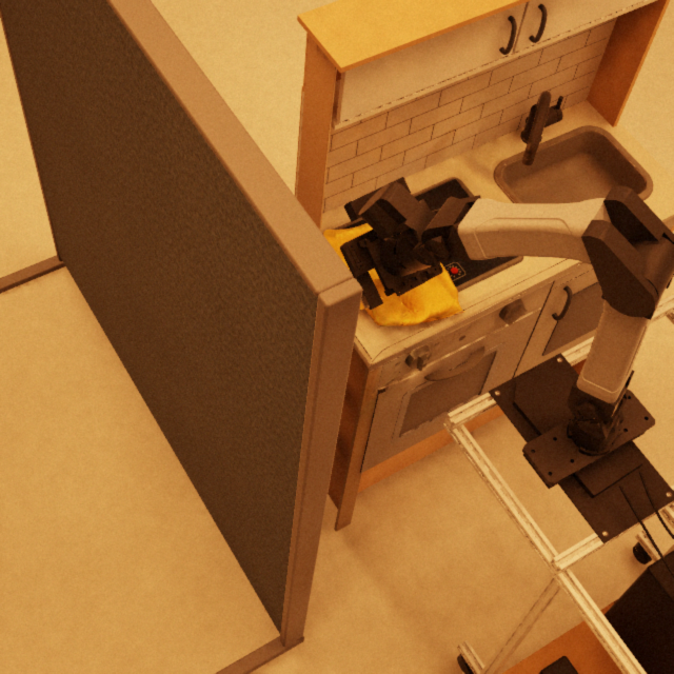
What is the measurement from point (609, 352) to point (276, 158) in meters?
1.499

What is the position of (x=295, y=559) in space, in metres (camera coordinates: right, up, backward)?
(-0.063, -0.339, -1.630)

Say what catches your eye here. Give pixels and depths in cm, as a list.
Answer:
- tap spout (531,145): 168.0 cm

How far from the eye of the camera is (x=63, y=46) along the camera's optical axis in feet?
5.093

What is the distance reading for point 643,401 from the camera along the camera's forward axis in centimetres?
238.8

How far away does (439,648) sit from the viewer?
80.96 inches

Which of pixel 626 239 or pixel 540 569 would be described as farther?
pixel 540 569

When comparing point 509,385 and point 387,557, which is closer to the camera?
point 509,385

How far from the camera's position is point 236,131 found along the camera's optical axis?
3.799ft

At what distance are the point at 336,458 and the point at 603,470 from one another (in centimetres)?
64.2

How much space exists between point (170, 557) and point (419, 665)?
52.7cm

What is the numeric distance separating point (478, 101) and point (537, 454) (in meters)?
0.587

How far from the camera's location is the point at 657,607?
1.828 metres

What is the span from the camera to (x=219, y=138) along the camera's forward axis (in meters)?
1.150

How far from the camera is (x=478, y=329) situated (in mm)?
1735

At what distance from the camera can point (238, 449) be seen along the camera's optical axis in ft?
5.431

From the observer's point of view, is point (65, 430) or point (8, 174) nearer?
point (65, 430)

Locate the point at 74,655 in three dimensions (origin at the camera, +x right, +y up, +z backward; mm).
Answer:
(-489, -593, -1995)
